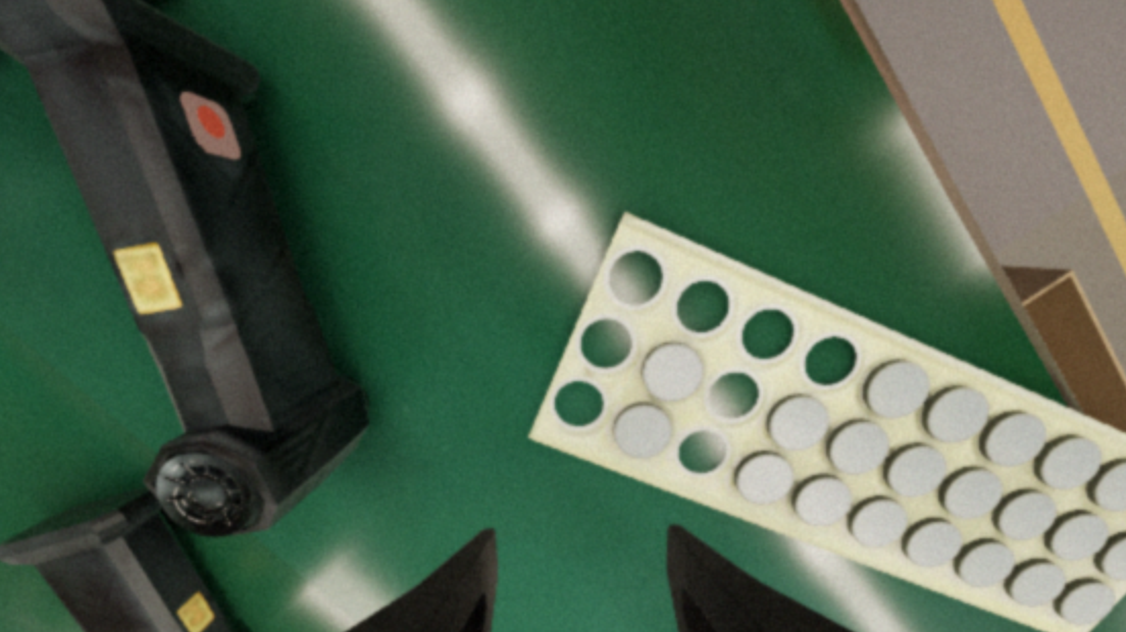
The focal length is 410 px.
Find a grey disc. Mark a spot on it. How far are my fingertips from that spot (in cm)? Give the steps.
Where the fingertips would meet: pixel (581, 548), depth: about 10.8 cm
Grey disc: pixel (643, 433), depth: about 18.8 cm
Forward = object depth - fingertip depth = 18.8 - 10.8 = 8.0 cm
Right of the fingertips: about 3.0 cm
Down from the fingertips: about -1.4 cm
Straight-line distance = sqrt(forward^2 + right^2 + down^2) = sqrt(8.0^2 + 3.0^2 + (-1.4)^2) = 8.7 cm
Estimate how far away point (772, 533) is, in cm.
20.9
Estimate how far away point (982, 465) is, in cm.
19.6
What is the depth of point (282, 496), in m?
0.129
